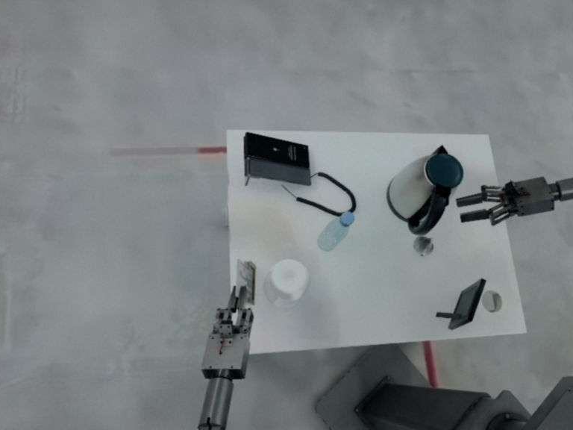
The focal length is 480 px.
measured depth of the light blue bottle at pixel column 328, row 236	1.18 meters
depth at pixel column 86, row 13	2.28 meters
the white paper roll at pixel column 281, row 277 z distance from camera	1.16 meters
